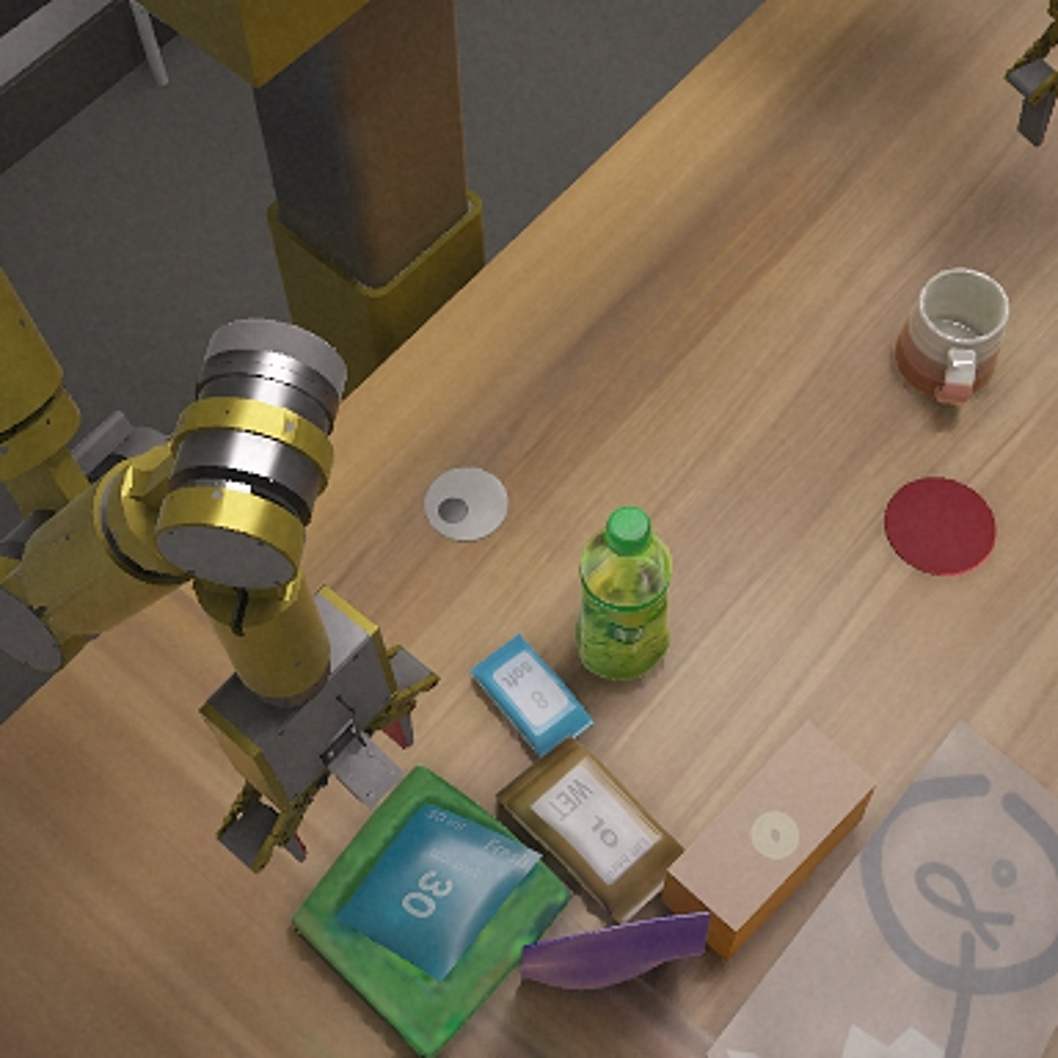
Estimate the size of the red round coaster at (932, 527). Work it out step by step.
Actual size ~ 8.7 cm
Edge pixels: (884, 526), (993, 526)
Apparent size = 993 - 884 = 109 px
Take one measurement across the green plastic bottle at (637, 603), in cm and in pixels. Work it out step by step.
Actual size ~ 6.2 cm
Edge pixels: (582, 602), (669, 605)
Apparent size = sqrt((669 - 582)**2 + (605 - 602)**2) = 87 px
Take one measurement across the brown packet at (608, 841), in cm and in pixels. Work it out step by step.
Actual size ~ 13.0 cm
Edge pixels: (533, 763), (657, 892)
Apparent size = sqrt((657 - 533)**2 + (892 - 763)**2) = 179 px
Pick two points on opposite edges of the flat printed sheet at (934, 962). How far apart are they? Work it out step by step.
Actual size ~ 17.4 cm
Edge pixels: (834, 887), (1044, 1046)
Apparent size = sqrt((1044 - 834)**2 + (1046 - 887)**2) = 263 px
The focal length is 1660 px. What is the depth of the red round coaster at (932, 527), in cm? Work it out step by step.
Depth = focal length * actual size / apparent size = 1660 * 8.7 / 109 = 132.5 cm
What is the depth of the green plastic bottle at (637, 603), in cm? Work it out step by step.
Depth = focal length * actual size / apparent size = 1660 * 6.2 / 87 = 118.3 cm
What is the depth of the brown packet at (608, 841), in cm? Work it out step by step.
Depth = focal length * actual size / apparent size = 1660 * 13.0 / 179 = 120.6 cm
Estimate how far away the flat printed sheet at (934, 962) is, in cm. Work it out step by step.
Depth = focal length * actual size / apparent size = 1660 * 17.4 / 263 = 109.8 cm
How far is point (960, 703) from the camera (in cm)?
125.2
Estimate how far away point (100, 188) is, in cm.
248.7
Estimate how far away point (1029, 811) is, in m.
1.210
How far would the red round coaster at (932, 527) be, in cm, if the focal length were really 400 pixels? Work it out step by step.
Depth = focal length * actual size / apparent size = 400 * 8.7 / 109 = 31.9 cm
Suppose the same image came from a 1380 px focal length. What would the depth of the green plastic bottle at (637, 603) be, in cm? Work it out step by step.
Depth = focal length * actual size / apparent size = 1380 * 6.2 / 87 = 98.3 cm
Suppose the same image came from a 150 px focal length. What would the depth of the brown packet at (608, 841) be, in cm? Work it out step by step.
Depth = focal length * actual size / apparent size = 150 * 13.0 / 179 = 10.9 cm
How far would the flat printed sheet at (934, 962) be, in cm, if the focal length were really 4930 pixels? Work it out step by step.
Depth = focal length * actual size / apparent size = 4930 * 17.4 / 263 = 326.2 cm
